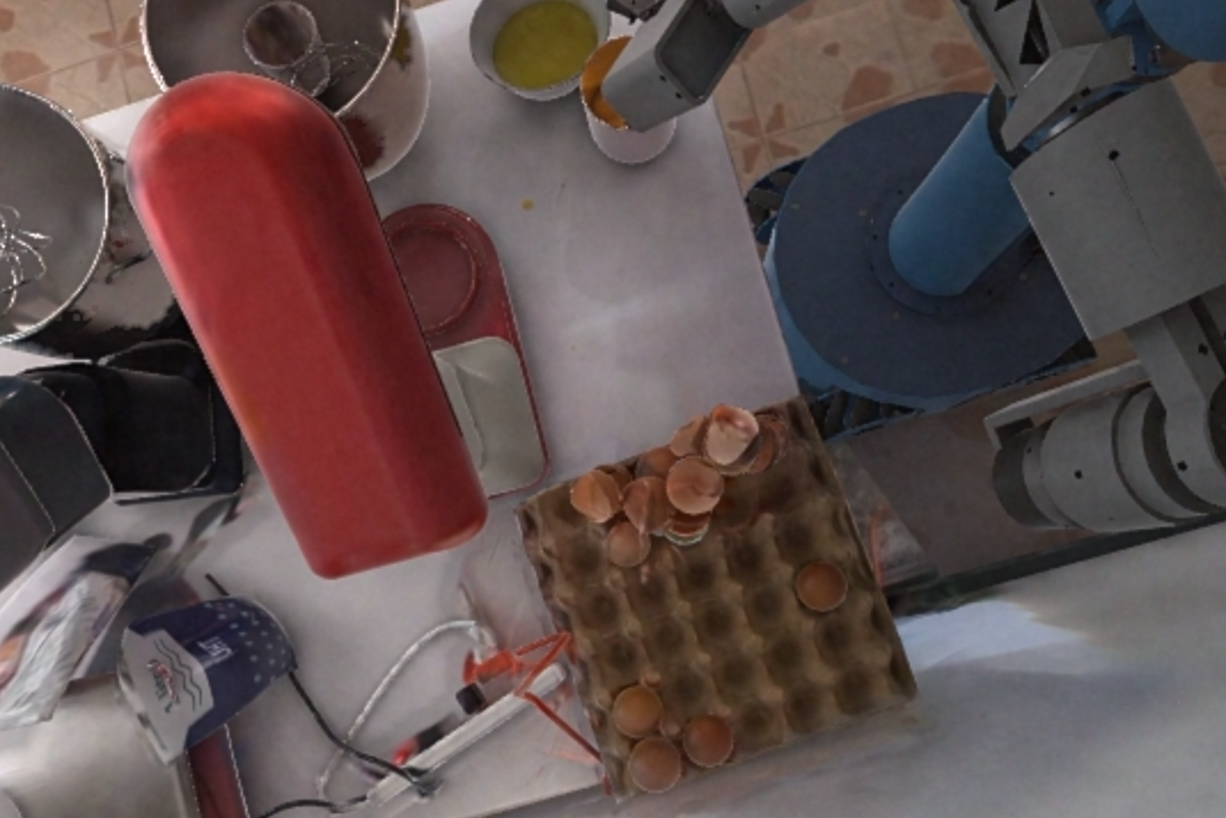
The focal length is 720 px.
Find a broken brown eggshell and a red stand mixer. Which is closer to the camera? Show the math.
Broken brown eggshell: pixel (720, 445), depth: about 59.4 cm
Red stand mixer: pixel (340, 310), depth: about 39.5 cm
Depths: 39.5 < 59.4
Answer: red stand mixer
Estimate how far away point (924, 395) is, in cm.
121.6
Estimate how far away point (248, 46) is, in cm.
69.4
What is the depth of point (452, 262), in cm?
73.0
